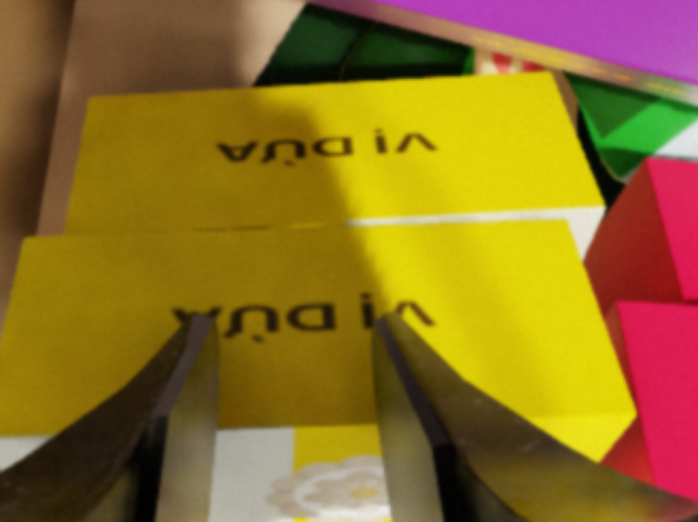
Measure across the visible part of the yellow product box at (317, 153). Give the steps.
Physical size: about 13.4 cm
Edge pixels: (81, 142), (589, 167)
Size in pixels = sqrt((589 - 81)^2 + (167 - 142)^2) = 509 px
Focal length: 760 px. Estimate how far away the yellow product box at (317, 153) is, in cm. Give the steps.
Depth = focal length * physical size / size in pixels = 760 * 13.4 / 509 = 20.0 cm
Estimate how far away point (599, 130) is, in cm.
24.2
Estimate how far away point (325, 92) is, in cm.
21.7
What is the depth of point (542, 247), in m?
0.182
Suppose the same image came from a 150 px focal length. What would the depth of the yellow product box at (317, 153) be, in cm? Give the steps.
Depth = focal length * physical size / size in pixels = 150 * 13.4 / 509 = 3.9 cm
